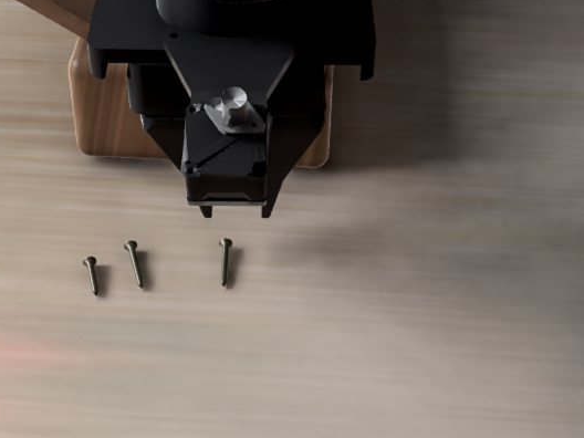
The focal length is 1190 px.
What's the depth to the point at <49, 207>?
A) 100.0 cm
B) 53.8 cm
B)
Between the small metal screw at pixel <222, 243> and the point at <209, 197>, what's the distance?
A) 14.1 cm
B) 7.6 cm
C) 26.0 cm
A)
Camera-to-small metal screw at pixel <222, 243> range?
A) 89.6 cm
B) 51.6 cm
B)
